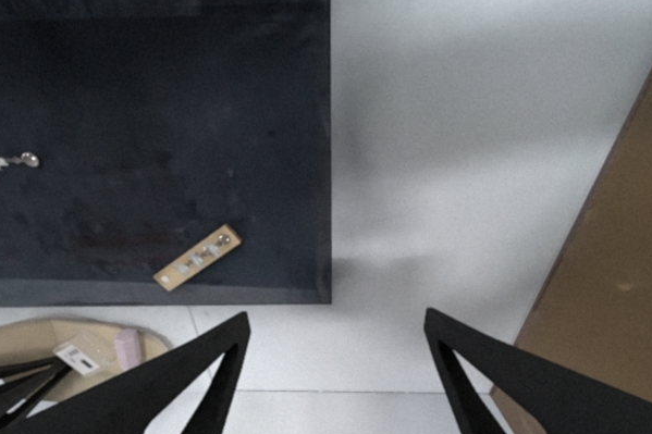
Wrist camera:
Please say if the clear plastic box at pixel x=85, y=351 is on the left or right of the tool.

Left

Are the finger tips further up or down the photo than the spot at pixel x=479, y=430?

Up

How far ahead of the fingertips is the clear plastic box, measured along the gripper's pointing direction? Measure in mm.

113 mm

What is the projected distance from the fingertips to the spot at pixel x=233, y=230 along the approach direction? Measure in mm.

132 mm

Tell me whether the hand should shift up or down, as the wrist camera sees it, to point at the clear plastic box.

Down

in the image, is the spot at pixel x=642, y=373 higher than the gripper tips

No

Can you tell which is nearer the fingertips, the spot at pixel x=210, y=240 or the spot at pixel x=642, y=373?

The spot at pixel x=210, y=240

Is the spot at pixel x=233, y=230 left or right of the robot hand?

Left

